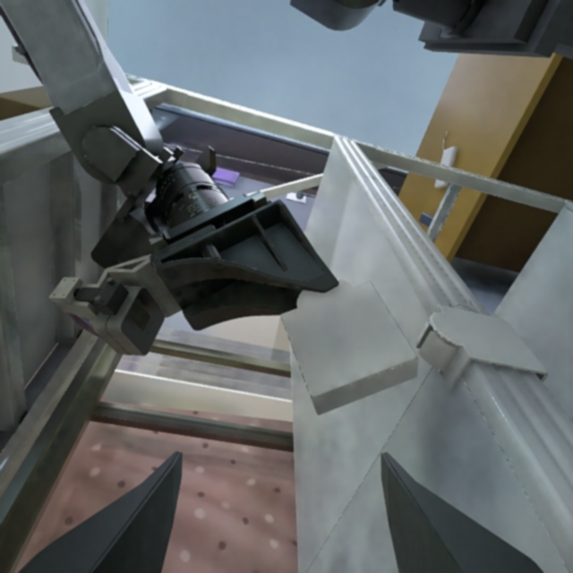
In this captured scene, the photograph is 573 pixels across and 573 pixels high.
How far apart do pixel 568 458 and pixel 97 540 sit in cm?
21.9

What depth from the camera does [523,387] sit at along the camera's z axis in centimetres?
24.8

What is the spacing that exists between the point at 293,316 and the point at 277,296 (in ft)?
0.170

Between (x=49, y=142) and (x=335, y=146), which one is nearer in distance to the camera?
(x=49, y=142)

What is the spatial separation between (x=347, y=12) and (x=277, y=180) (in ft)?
5.529

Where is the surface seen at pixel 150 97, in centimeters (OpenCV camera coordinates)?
(-24.7, -34.4, 72.1)

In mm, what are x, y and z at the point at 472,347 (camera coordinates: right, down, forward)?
(124, 41, 264)

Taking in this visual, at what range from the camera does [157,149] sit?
1.172ft

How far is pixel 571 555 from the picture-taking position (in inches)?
6.55

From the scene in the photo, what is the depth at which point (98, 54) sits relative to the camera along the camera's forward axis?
0.309 m

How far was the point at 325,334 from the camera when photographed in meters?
0.228

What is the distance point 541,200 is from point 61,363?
3.571 ft

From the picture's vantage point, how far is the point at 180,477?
0.171 m

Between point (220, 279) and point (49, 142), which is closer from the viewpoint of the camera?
point (220, 279)

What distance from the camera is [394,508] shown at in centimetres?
15.2

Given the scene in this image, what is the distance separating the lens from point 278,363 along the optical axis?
105.3 centimetres

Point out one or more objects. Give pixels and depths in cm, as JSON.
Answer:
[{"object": "light grey clip", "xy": [477, 342], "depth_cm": 27.2}]

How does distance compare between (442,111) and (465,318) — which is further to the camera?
(442,111)
